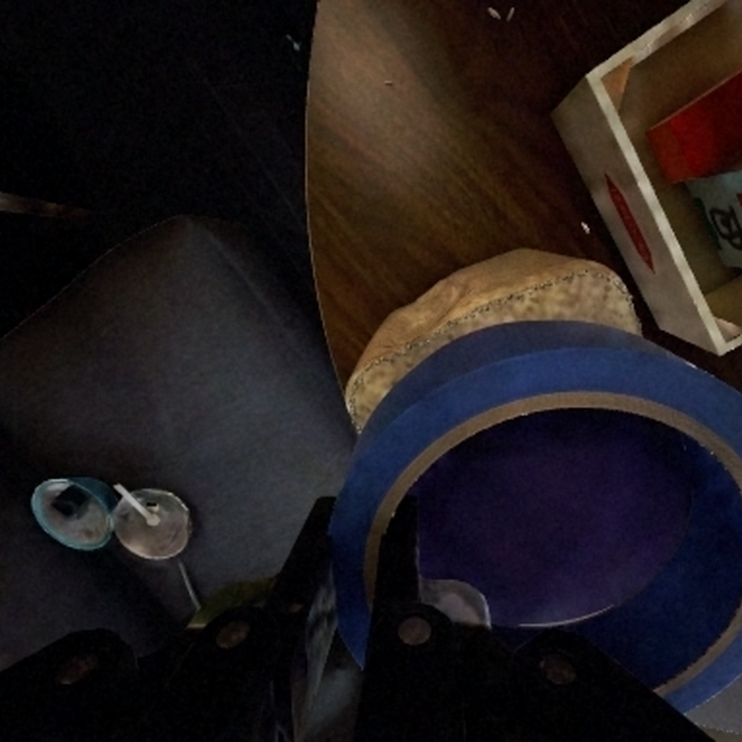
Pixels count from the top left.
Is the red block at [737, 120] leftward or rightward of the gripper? Right
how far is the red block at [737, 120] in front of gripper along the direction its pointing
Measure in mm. 129 mm
